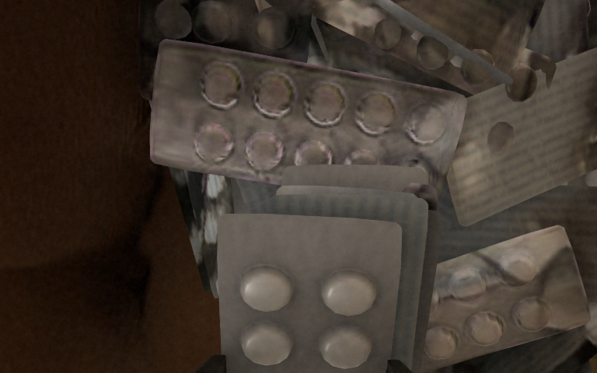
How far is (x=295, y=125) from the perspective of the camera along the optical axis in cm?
13.0

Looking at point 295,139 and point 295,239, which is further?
point 295,139

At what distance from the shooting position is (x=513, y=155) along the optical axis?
0.141 m

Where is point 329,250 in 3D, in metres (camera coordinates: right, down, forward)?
(0.006, 0.012, 0.098)

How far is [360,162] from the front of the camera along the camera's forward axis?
0.430 ft

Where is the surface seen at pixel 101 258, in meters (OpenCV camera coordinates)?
(-0.058, 0.021, 0.150)

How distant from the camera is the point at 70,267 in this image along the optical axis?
139mm

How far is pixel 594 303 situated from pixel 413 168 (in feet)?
0.279

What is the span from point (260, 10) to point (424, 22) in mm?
41

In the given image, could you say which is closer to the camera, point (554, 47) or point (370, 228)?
point (370, 228)

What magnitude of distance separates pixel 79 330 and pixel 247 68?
87 mm

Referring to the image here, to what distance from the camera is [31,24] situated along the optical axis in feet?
0.356

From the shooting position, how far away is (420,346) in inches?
5.06

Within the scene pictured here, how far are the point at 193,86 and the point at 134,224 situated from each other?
0.057m

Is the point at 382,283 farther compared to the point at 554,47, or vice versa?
the point at 554,47

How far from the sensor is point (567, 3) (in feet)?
0.445

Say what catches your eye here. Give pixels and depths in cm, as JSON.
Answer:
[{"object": "blister pack", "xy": [504, 292], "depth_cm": 14.2}]

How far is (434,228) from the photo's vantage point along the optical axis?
0.384 feet
